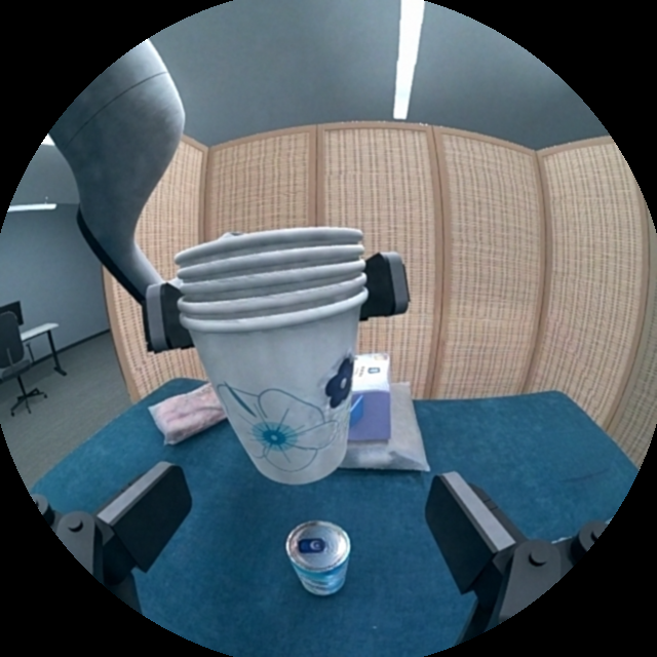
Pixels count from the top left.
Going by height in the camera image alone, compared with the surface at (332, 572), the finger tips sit higher.
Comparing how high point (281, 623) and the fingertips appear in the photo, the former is lower.
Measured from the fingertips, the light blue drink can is 15.5 cm away.
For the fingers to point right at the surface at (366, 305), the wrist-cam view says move up.
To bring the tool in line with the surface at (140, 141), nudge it left.
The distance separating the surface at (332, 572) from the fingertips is 15.2 cm.
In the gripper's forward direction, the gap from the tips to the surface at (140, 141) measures 2.8 cm.
